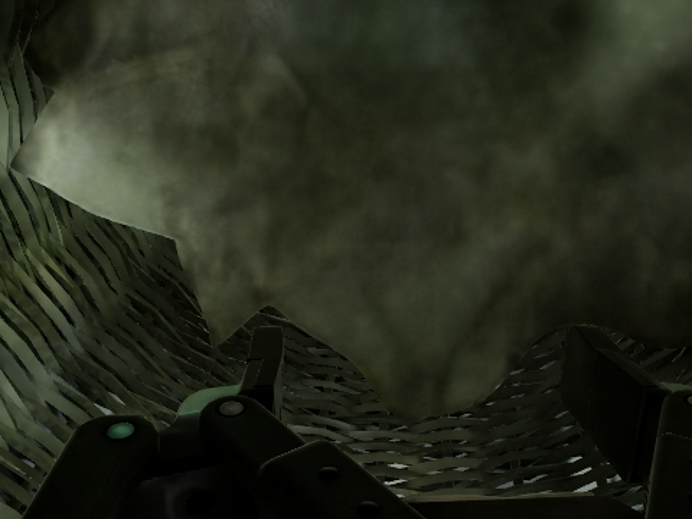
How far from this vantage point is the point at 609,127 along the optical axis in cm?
16.7

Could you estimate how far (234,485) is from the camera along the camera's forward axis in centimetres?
11.1

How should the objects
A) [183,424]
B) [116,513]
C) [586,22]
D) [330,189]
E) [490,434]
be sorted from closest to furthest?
[116,513]
[183,424]
[586,22]
[330,189]
[490,434]

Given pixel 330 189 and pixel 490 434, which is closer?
pixel 330 189

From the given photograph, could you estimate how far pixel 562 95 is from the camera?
162 millimetres

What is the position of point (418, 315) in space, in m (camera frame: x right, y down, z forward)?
(0.021, 0.016, 0.177)

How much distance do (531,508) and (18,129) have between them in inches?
6.67

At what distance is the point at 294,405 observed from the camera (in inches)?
9.82

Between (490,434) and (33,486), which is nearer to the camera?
(33,486)

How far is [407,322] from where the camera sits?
17.8 cm

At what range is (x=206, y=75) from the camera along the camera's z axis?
0.16 m

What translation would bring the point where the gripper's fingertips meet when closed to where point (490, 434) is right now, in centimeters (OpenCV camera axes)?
(3.4, 4.2, 6.3)

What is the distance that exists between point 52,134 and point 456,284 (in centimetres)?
11.3

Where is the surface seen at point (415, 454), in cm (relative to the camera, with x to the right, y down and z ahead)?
(2.6, 7.4, 23.6)

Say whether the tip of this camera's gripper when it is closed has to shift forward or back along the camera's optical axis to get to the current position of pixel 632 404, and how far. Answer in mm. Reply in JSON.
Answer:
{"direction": "back", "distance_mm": 40}

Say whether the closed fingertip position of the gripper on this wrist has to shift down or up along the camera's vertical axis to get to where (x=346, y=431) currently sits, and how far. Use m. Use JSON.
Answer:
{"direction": "down", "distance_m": 0.044}

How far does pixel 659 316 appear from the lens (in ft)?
0.58

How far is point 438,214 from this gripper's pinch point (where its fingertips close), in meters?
0.04

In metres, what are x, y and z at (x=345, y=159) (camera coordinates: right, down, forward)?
(0.000, -0.027, 0.171)

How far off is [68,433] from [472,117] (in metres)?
0.15

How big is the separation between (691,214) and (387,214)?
8.4 cm

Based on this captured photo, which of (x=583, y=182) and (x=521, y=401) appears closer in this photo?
(x=583, y=182)

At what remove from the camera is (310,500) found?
0.277ft

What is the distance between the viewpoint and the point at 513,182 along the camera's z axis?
0.17 metres

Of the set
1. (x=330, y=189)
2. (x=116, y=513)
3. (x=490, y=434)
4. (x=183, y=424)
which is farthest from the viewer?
(x=490, y=434)
